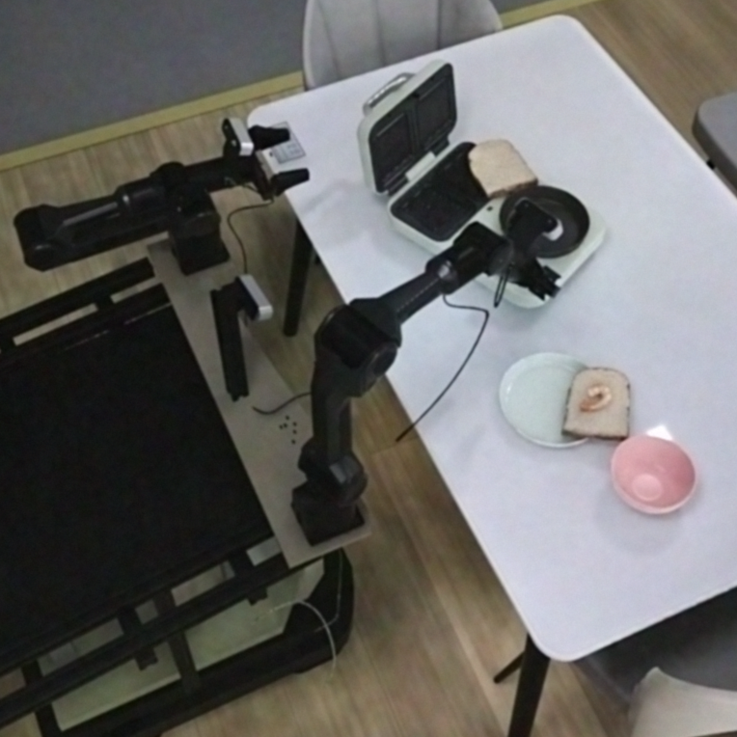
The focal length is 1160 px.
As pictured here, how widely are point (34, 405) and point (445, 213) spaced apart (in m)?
0.816

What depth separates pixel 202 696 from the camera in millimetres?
2341

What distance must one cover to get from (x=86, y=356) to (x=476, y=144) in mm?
844

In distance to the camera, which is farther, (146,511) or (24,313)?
(24,313)

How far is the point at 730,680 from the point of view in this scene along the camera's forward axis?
1.987m

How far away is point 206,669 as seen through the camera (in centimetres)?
230.9

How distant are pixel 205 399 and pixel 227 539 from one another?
0.273 meters

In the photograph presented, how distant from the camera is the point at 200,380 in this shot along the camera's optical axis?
79.78 inches

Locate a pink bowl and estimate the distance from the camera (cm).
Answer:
[641, 470], 188.6 cm

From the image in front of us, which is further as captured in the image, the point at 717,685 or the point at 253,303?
the point at 717,685

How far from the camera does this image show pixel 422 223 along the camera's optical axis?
2.123 meters

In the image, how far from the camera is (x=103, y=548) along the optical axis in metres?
1.847

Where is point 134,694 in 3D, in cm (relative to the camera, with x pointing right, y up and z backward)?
(-42.4, -58.7, -212.7)

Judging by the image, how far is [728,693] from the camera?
162.6 centimetres

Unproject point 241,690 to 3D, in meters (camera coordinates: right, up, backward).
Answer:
(-0.256, -0.645, -2.374)

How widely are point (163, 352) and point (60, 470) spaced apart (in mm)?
281

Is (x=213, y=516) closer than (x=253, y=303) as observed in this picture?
No

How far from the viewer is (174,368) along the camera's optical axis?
6.692 feet
